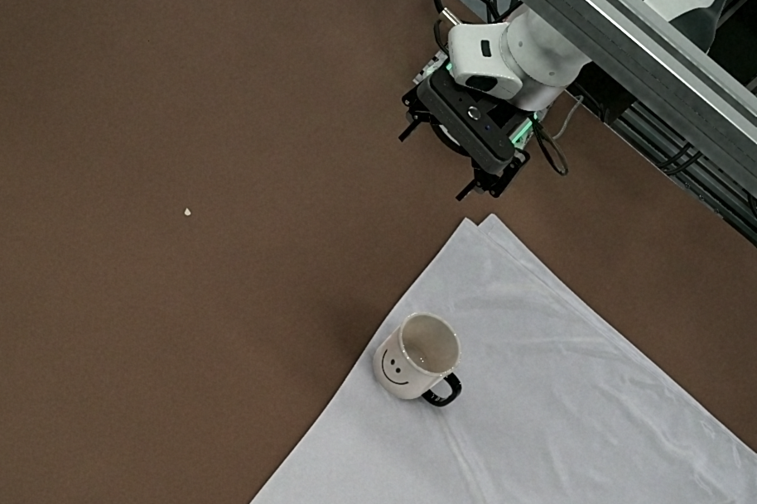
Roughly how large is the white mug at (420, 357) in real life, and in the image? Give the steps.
True size ≈ 12.0 cm
Endpoints: (411, 398), (431, 313)
Size in the image = √((431 - 411)² + (398 - 313)²) = 87 px
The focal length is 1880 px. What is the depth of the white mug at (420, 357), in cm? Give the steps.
Depth = focal length · true size / size in the image = 1880 · 12.0 / 87 = 259.3 cm
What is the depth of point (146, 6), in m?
2.666
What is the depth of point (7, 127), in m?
2.476
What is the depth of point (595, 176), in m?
2.923
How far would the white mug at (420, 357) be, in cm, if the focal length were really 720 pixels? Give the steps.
Depth = focal length · true size / size in the image = 720 · 12.0 / 87 = 99.3 cm
